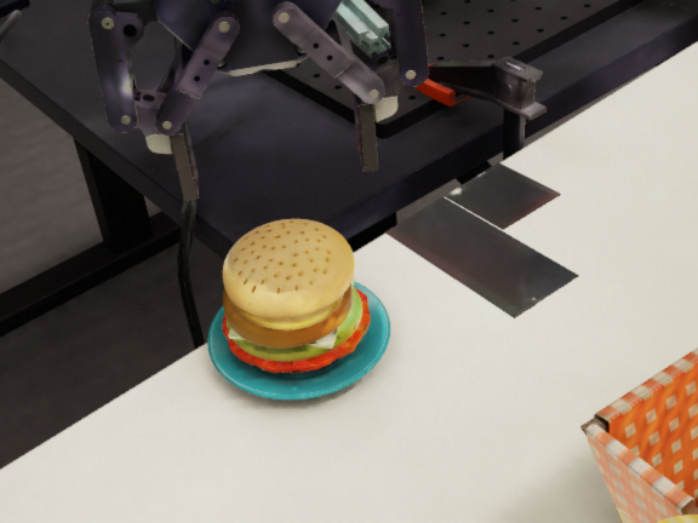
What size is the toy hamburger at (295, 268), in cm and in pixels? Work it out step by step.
Actual size ~ 6.7 cm
Endpoints: (223, 268), (354, 268)
Size in the image = 354 - 223 = 131 px
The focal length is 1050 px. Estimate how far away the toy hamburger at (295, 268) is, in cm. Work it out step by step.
Depth = focal length * actual size / size in the image = 1050 * 6.7 / 131 = 53.7 cm
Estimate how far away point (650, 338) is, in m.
0.538
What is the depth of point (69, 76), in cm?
85.6
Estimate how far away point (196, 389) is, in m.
0.557
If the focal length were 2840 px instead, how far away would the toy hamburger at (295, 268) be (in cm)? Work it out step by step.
Depth = focal length * actual size / size in the image = 2840 * 6.7 / 131 = 145.3 cm
